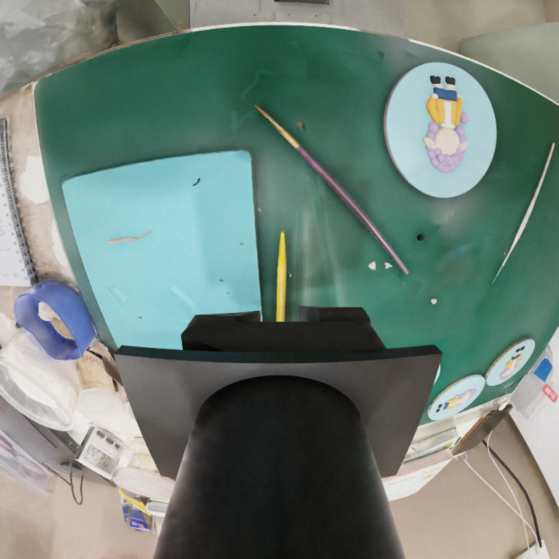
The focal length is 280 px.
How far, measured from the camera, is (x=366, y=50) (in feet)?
0.404

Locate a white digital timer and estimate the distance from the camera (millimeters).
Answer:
(102,453), 296 millimeters

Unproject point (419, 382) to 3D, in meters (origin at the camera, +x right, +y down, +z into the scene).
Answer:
(0.045, 0.033, 0.077)

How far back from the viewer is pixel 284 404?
6.3 cm

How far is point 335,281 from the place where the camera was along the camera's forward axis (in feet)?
0.678

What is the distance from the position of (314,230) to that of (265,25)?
0.137 m

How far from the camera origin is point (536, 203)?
0.588 feet

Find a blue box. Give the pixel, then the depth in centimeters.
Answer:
(146, 525), 38.8 centimeters

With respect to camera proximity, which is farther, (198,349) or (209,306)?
(209,306)

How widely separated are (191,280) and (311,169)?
10.8cm

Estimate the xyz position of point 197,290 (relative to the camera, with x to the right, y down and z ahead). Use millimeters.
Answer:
(-57, 7, 190)

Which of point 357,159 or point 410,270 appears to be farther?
point 410,270

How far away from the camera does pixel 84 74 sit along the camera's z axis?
113 mm

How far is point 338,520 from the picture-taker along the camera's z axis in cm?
3.4

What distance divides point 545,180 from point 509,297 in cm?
13.4

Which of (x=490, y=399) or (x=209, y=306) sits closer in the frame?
(x=209, y=306)

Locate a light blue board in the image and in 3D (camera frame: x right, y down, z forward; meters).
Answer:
(156, 301), at (-0.091, 0.016, 0.193)

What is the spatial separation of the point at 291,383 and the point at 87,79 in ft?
0.670

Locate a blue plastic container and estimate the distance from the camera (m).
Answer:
(25,311), 0.185 m

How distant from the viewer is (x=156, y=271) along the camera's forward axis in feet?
0.590

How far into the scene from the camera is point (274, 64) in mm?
127
